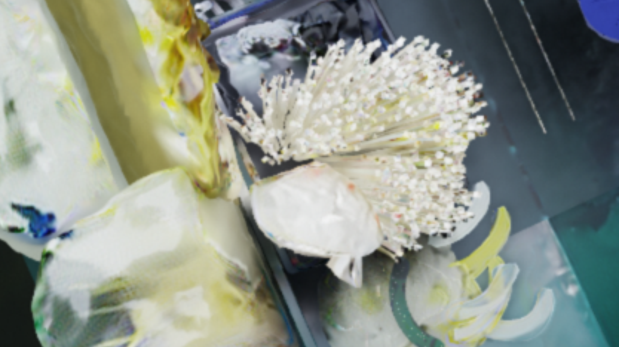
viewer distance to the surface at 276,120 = 1.52 m
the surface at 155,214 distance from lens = 1.39 m
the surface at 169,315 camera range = 1.38 m
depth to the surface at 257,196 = 1.38 m
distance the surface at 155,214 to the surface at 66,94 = 0.10 m
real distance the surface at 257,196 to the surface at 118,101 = 0.13 m
